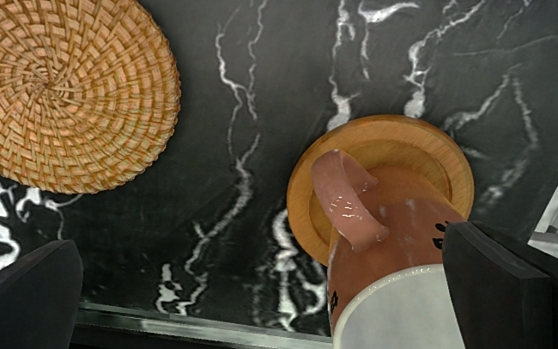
Quick one: how much further out is point (234,64) than point (474,259) (centimetres)?

around 13.6 centimetres

Quick one: how much further out is point (240,305) than point (315,48) (centimetres)?

around 7.4 centimetres

Quick one: how much further out is point (280,112) than point (332,271) (centimetres)?

around 3.8 centimetres

Find the depth of point (217,64). Measure in centimetres.

around 26.4 centimetres

Point (240,305) from point (332,271), distance (centimetres)?

around 11.2 centimetres

I'm wondering how far point (234,64) is from point (280,112). Measure in centimetres.

around 3.0 centimetres

